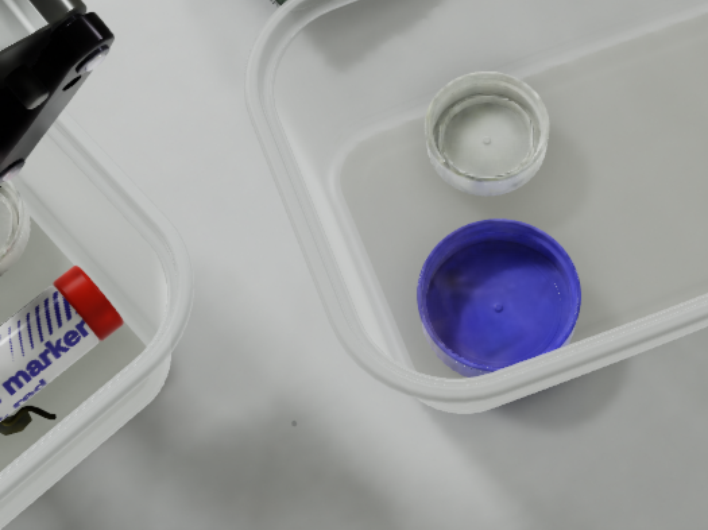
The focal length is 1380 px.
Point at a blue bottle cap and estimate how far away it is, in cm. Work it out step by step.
Pixel: (476, 304)
Endpoints: (421, 319), (574, 264)
Apparent span = √((574 − 421)² + (319 − 264)²) = 163 px
True span ≈ 4.0 cm
Distance from the camera = focal length × true span / apparent span = 1380 × 4.0 / 163 = 33.9 cm
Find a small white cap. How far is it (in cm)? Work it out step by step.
Pixel: (479, 122)
Endpoints: (486, 71), (486, 196)
Apparent span = 196 − 71 = 125 px
True span ≈ 3.4 cm
Distance from the camera = focal length × true span / apparent span = 1380 × 3.4 / 125 = 37.5 cm
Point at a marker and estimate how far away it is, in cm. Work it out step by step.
Pixel: (65, 308)
Endpoints: (16, 312), (63, 371)
Apparent span = √((63 − 16)² + (371 − 312)²) = 75 px
True span ≈ 1.8 cm
Distance from the camera = focal length × true span / apparent span = 1380 × 1.8 / 75 = 33.1 cm
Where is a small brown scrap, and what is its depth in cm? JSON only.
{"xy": [23, 420], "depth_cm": 33.8}
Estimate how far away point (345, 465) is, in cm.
33.3
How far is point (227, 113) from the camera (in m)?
0.38
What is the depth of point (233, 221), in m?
0.36
